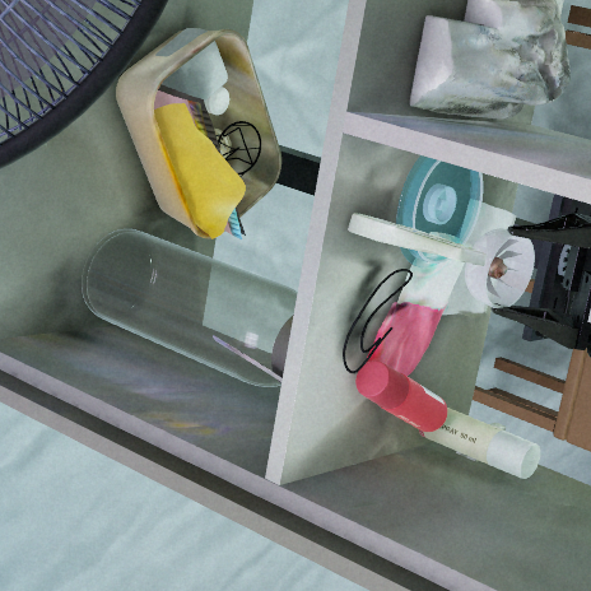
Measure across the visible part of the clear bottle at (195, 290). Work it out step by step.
True size ≈ 10.2 cm
Edge pixels: (173, 350), (208, 256)
Size in the image = √((208 − 173)² + (350 − 256)²) = 100 px
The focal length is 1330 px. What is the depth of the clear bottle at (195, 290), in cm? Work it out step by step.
Depth = focal length × true size ÷ size in the image = 1330 × 10.2 ÷ 100 = 135.7 cm
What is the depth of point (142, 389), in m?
1.275
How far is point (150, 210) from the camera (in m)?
1.452
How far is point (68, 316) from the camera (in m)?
1.401
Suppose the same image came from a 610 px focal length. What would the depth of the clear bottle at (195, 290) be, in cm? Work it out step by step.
Depth = focal length × true size ÷ size in the image = 610 × 10.2 ÷ 100 = 62.2 cm
